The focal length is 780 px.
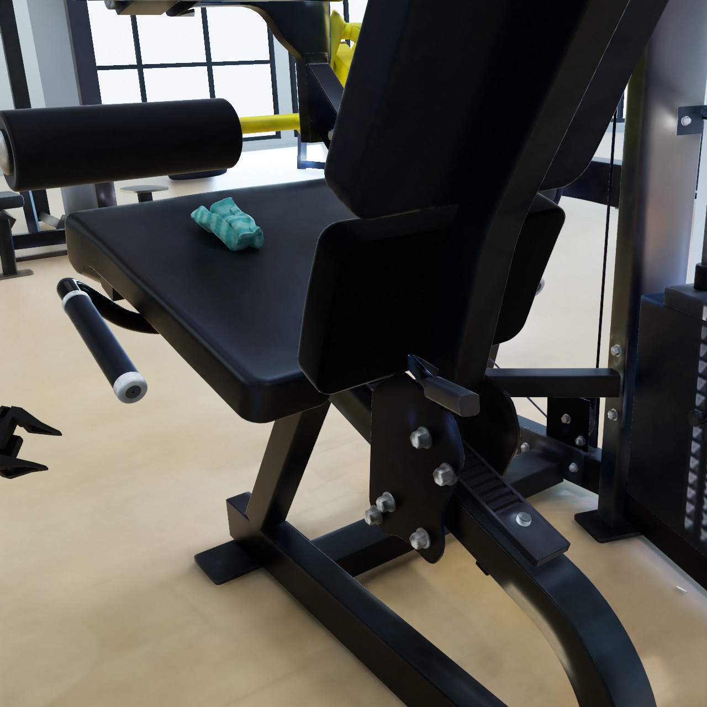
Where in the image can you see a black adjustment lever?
(441, 391)

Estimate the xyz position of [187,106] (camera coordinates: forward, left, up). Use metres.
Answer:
(1.575, 0.334, 0.497)

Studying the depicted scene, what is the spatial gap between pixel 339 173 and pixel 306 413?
517 millimetres

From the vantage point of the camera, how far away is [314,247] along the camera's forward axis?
113.4 centimetres

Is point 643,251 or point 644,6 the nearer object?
point 644,6

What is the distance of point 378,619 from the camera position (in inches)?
44.27

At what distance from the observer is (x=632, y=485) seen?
54.54 inches

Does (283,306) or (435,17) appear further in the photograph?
(283,306)

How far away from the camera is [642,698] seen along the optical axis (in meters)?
0.752

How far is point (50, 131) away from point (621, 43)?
1062 millimetres

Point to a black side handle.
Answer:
(89,322)

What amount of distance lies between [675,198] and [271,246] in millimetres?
675

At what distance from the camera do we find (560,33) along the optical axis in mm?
612

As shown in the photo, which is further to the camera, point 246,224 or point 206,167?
point 206,167

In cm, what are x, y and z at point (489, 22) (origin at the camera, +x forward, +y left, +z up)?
(61.8, -10.7, 26.1)

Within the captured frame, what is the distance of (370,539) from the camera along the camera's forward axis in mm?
1360

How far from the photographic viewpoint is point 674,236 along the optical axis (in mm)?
1308

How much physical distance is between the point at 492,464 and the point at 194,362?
376mm

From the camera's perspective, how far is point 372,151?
2.130 feet
